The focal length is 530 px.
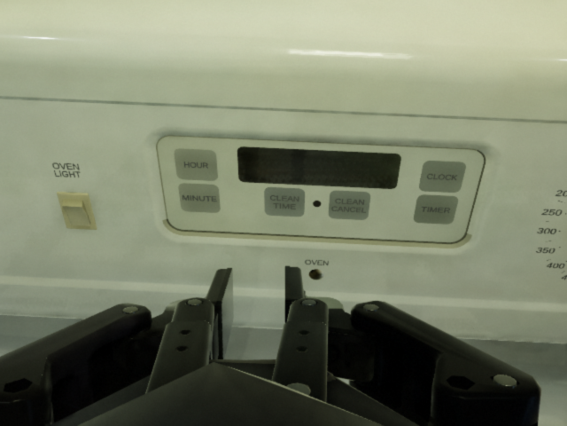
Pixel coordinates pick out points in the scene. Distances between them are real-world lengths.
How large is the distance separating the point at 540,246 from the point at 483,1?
0.11 m

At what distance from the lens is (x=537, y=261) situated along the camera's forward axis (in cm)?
25.0

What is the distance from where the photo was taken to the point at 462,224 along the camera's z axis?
243mm

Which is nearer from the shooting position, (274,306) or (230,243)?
(230,243)

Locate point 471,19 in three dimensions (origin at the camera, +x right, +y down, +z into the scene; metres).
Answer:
(0.074, -0.076, 0.207)

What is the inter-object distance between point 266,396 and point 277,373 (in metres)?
0.04

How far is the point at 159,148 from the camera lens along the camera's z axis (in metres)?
0.23

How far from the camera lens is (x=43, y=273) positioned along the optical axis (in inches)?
10.55

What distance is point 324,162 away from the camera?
22.6 centimetres

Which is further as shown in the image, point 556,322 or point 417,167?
point 556,322

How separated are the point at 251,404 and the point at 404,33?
170mm

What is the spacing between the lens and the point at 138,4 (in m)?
0.21

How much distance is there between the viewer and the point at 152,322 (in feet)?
0.53

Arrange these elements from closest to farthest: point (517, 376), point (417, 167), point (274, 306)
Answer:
point (517, 376) → point (417, 167) → point (274, 306)

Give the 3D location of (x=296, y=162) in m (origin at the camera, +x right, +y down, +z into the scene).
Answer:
(0.006, -0.022, 0.227)

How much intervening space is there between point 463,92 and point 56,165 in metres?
0.17

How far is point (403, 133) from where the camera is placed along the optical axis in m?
0.21

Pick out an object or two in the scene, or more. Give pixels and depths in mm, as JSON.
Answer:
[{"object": "rocker switch", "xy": [79, 217], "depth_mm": 243}]
